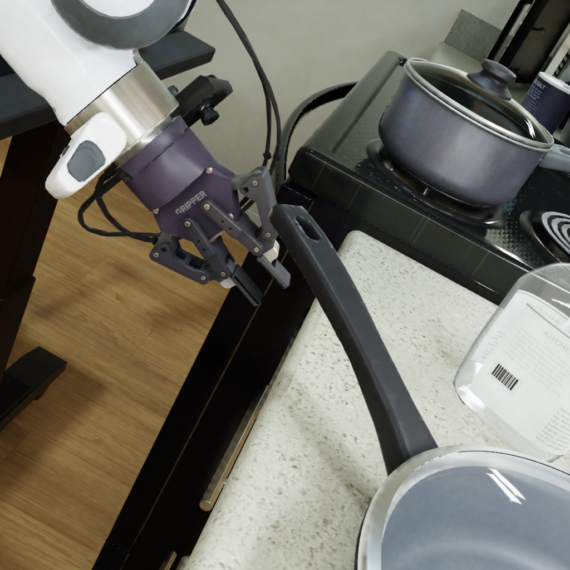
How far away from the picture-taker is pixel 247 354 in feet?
3.05

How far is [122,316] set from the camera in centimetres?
198.9

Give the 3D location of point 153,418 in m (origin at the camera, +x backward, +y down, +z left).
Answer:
(-1.734, 0.301, 0.294)

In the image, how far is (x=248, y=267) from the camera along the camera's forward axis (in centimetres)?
88.2

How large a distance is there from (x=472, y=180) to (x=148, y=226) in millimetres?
1703

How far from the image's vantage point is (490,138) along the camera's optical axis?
81.1 centimetres

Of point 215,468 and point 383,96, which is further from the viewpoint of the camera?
point 383,96

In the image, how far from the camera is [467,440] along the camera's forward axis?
59.0cm

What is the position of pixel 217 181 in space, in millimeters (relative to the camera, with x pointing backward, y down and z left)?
(-663, -89, 58)

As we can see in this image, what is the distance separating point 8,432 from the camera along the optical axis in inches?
60.06

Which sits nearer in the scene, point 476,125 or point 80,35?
point 80,35

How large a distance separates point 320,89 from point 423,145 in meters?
1.62

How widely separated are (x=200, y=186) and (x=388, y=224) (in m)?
0.24

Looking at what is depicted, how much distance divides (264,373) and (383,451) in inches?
18.88

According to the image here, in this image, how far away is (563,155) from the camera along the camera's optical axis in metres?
0.91

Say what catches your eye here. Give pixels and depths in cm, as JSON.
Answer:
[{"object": "grey pot", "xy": [447, 151], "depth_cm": 82.7}, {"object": "frying pan", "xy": [383, 399], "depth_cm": 46.7}, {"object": "black panel", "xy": [249, 417], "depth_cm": 81.3}]

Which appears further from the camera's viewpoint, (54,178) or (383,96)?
(383,96)

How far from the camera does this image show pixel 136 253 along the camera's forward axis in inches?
89.02
